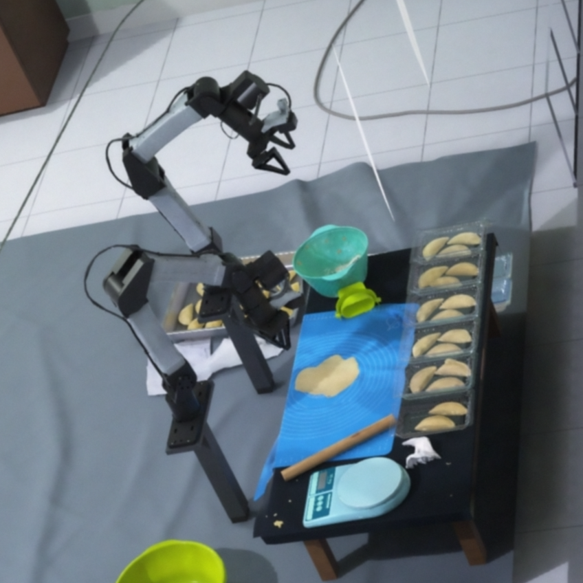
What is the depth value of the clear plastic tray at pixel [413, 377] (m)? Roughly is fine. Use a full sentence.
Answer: The distance between the lens and the clear plastic tray at pixel [413, 377] is 4.5 m.
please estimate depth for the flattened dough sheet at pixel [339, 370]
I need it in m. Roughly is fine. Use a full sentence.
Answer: The range from the camera to the flattened dough sheet at pixel [339, 370] is 4.6 m.
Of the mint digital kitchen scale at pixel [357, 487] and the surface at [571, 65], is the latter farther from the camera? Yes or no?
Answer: yes
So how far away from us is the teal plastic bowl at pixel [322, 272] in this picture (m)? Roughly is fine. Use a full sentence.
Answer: The teal plastic bowl at pixel [322, 272] has a depth from the camera of 4.9 m.
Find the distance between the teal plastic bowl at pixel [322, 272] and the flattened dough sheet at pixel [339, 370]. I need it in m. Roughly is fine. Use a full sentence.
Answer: The distance from the teal plastic bowl at pixel [322, 272] to the flattened dough sheet at pixel [339, 370] is 0.4 m.
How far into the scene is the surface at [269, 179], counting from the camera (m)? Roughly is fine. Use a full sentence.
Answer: The surface at [269, 179] is at a depth of 5.7 m.
